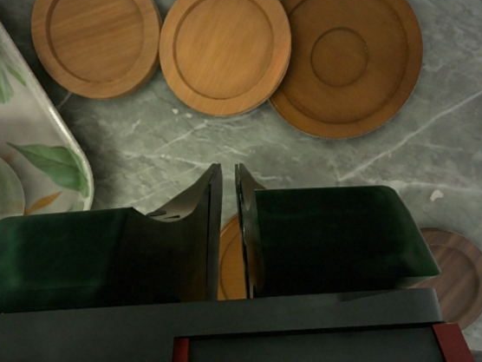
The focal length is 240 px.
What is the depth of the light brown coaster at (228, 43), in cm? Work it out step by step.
Actual span ≈ 9.0 cm
Opposite edges: (159, 45), (291, 45)
Span in the image = 291 - 159 = 132 px
Distance = focal length * actual span / span in the image = 240 * 9.0 / 132 = 16.4 cm
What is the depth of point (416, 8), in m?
0.17
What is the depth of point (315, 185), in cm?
18.7
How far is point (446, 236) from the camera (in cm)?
18.1
